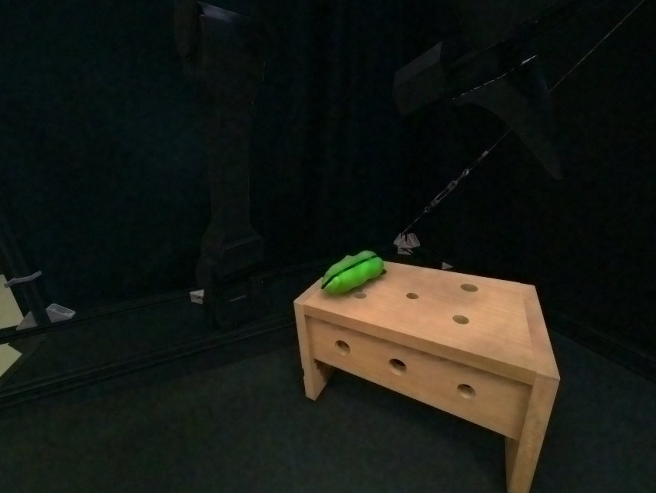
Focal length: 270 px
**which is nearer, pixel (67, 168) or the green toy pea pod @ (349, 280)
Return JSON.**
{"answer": "green toy pea pod @ (349, 280)"}

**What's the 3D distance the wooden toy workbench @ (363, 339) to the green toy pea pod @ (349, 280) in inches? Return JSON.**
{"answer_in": 2.2}

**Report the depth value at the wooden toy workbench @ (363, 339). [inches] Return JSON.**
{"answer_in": 10.0}

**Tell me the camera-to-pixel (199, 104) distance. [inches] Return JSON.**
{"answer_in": 20.9}

